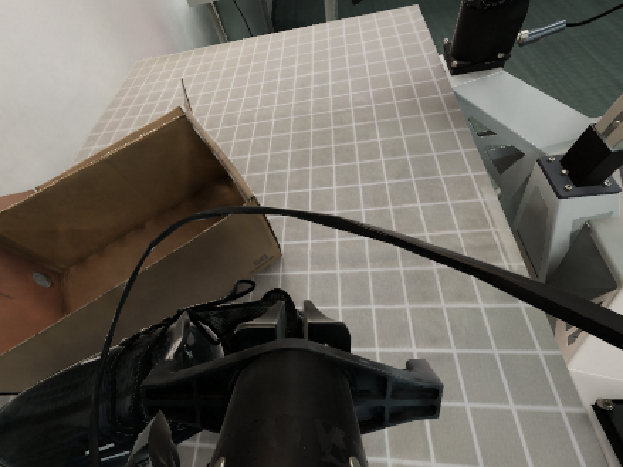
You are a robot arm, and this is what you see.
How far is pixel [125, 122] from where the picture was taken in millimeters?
621
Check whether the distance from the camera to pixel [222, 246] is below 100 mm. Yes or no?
no
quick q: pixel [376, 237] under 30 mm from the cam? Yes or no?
no
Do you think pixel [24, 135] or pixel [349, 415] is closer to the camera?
pixel [349, 415]
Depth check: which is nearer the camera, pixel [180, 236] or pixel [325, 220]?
pixel [325, 220]
